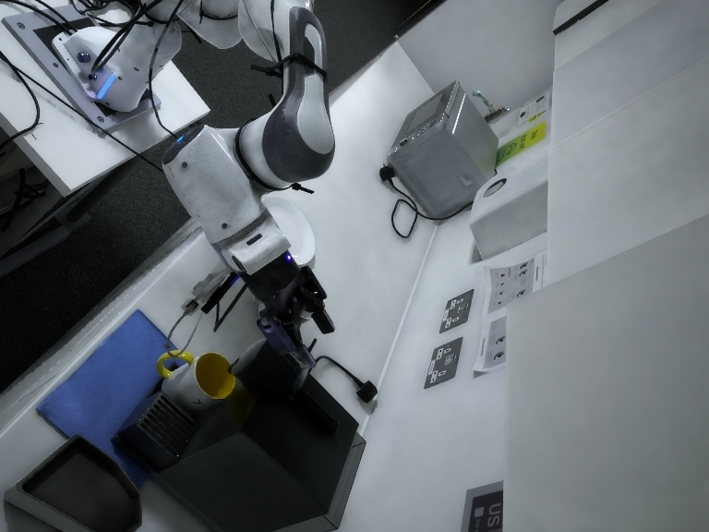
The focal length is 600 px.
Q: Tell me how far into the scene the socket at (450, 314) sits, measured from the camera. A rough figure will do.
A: about 155 cm
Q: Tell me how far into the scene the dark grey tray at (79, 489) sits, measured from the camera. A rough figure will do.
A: about 82 cm
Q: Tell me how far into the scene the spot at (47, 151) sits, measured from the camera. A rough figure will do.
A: about 123 cm
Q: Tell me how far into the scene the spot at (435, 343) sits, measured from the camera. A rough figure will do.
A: about 149 cm
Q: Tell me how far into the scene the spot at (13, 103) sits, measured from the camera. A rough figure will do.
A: about 122 cm
